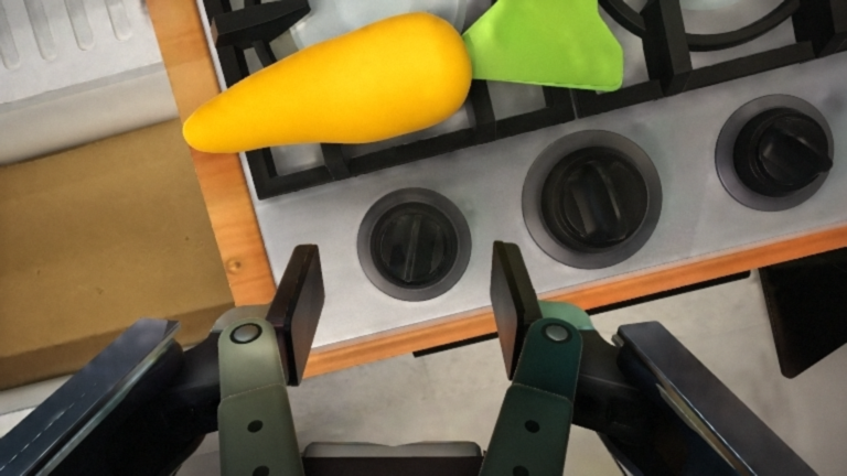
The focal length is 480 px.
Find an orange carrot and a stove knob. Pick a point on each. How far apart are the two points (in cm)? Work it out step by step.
Orange carrot: at (387, 99), depth ≈ 16.4 cm
Stove knob: at (417, 228), depth ≈ 19.0 cm
Difference across the image ≈ 4.5 cm
Depth difference = 19.0 - 16.4 = 2.6 cm
Total distance = sqrt(difference across the image^2 + depth difference^2) = sqrt(4.5^2 + 2.6^2) = 5.2 cm
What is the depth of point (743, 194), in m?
0.206
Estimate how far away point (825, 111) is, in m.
0.204
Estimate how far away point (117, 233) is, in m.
0.321
